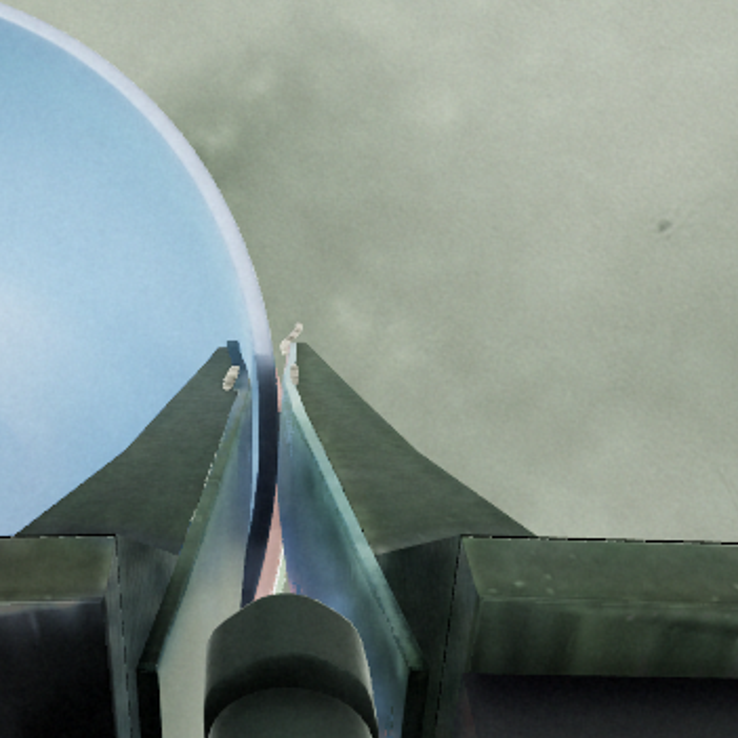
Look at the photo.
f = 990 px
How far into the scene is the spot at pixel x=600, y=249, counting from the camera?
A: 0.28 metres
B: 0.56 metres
A
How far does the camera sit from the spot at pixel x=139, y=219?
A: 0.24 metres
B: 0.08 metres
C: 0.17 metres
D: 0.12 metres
C
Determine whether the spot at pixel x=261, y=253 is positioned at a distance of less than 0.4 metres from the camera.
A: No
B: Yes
B
